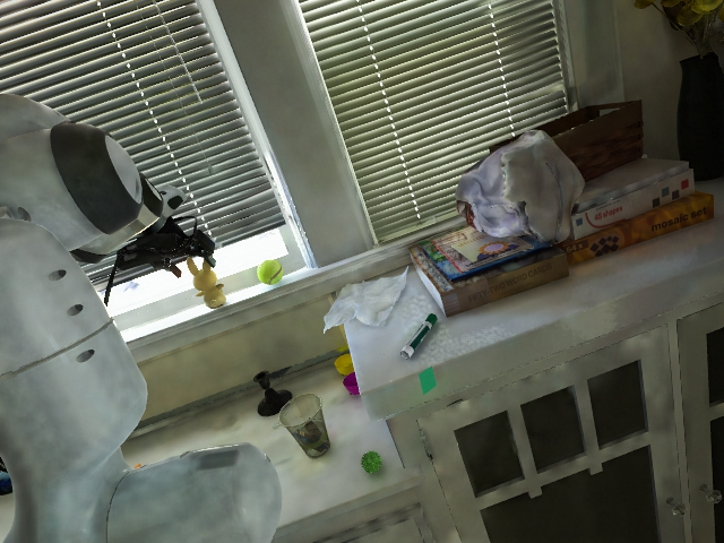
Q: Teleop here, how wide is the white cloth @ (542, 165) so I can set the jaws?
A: 212 mm.
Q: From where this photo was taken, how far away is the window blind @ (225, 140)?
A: 983 mm.
